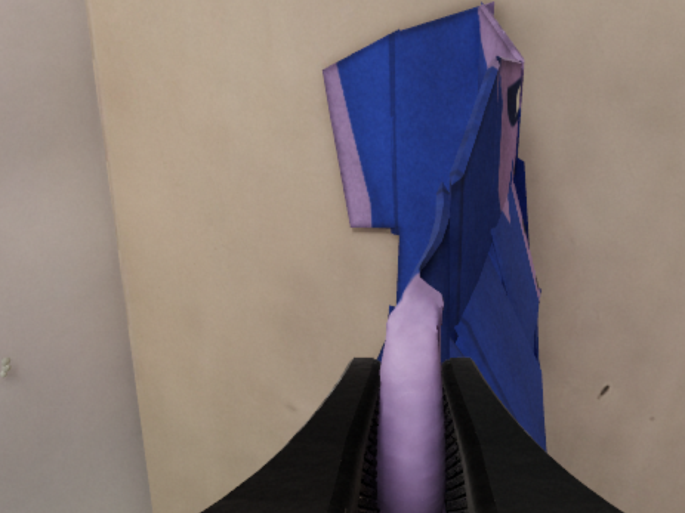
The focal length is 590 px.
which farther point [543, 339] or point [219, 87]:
point [219, 87]
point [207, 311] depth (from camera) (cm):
58.6
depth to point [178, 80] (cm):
48.3
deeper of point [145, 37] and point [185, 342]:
point [185, 342]
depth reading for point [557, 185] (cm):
34.4
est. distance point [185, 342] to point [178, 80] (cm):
27.3
